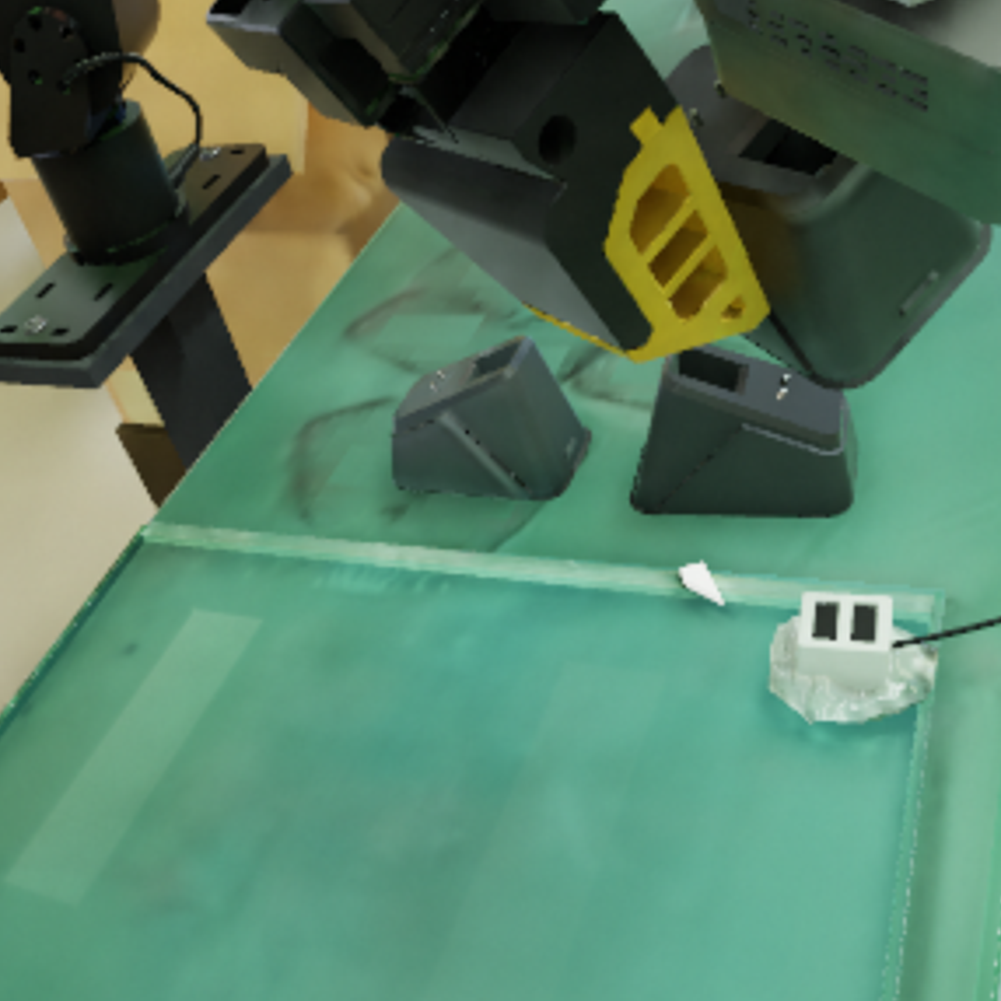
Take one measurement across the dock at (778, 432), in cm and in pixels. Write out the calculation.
Physical span ≈ 6.3 cm
Endpoints: (647, 427), (857, 436)
Span in pixels = √((857 - 647)² + (436 - 427)²) = 210 px
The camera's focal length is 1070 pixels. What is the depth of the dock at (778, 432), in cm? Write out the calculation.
Distance = focal length × physical span / span in pixels = 1070 × 6.3 / 210 = 32.1 cm
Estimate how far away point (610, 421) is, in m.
0.38
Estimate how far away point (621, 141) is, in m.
0.14
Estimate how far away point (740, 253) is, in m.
0.17
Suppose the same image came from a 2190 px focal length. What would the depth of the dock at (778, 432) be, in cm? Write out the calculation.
Distance = focal length × physical span / span in pixels = 2190 × 6.3 / 210 = 65.7 cm
